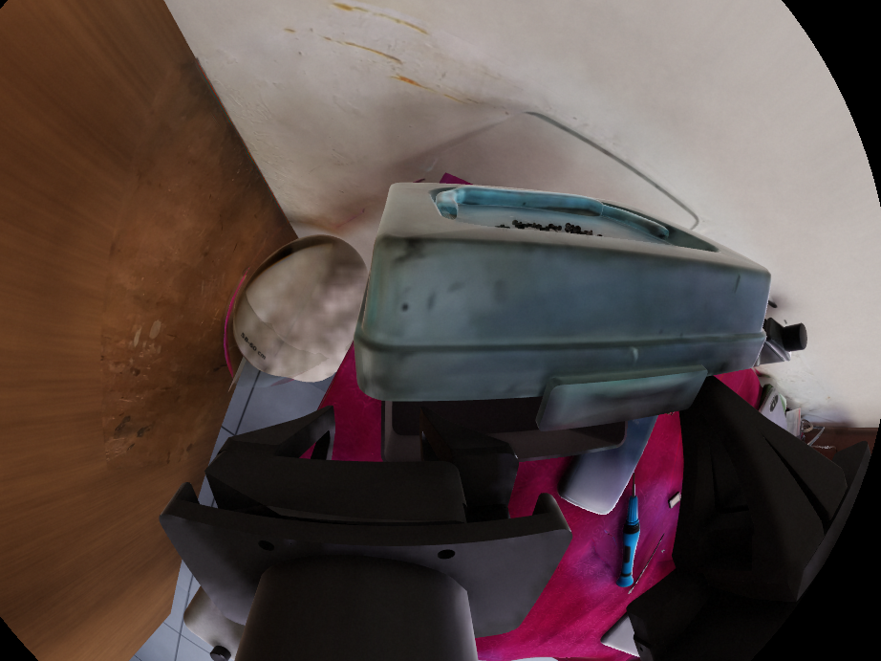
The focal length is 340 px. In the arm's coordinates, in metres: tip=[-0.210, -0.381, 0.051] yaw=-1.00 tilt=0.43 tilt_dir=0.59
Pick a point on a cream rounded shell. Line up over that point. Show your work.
Cream rounded shell: pixel (322, 295)
Spot straight below the gripper: (382, 402)
Error right in the picture: about -0.091 m
Error up in the picture: about 0.121 m
Picture right, in the arm's axes = (cos(yaw), sin(yaw)) = (cos(-1.00), sin(-1.00)) = (0.540, -0.841)
Picture up, in the arm's axes = (-sin(yaw), cos(yaw)) = (0.841, 0.540)
Move = error right * picture right + error up * picture up = -0.091 * (0.540, -0.841) + 0.121 * (0.841, 0.540) = (0.053, 0.142) m
Goal = tip + move = (-0.210, -0.381) + (0.053, 0.142) = (-0.157, -0.239) m
Distance to move = sqrt(0.053^2 + 0.142^2) = 0.152 m
Lined up already (within 0.02 m)? 0.152 >= 0.02, so no
